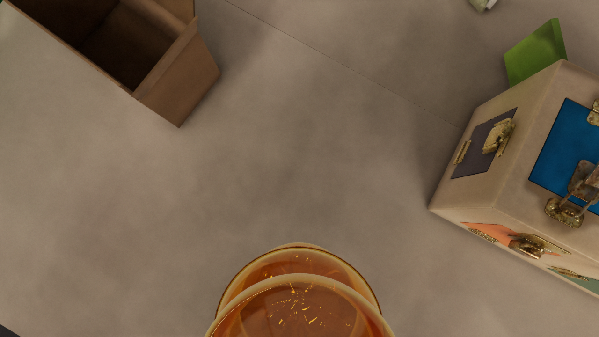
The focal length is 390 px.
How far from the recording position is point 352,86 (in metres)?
0.405

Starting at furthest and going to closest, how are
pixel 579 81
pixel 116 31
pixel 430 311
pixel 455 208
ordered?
pixel 116 31
pixel 430 311
pixel 455 208
pixel 579 81

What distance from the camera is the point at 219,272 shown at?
1.258 ft

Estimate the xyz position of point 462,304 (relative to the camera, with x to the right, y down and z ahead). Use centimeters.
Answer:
(16.0, 13.4, 38.1)

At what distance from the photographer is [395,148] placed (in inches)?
15.67

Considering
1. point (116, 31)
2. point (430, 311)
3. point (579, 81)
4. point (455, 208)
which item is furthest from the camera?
point (116, 31)

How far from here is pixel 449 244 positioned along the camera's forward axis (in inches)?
15.26

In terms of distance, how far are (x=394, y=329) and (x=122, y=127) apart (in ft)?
1.120

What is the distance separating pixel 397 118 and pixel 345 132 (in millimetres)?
56

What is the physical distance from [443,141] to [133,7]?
13.57 inches

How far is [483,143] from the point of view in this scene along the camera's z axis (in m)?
0.333

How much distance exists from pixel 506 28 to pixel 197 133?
34.6cm

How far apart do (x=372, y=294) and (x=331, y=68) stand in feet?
0.972

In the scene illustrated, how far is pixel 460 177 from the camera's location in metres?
0.347

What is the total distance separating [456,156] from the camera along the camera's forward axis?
1.265 feet

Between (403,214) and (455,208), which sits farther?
(403,214)

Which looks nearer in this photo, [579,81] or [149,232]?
[579,81]

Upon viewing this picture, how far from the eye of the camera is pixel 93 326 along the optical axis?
37.7cm

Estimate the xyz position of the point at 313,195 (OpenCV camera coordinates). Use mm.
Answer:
(14, 28, 392)

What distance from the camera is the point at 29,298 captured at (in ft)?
1.246

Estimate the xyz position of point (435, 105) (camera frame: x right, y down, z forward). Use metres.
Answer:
(0.142, -0.066, 0.403)

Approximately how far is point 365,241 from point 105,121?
0.293 metres
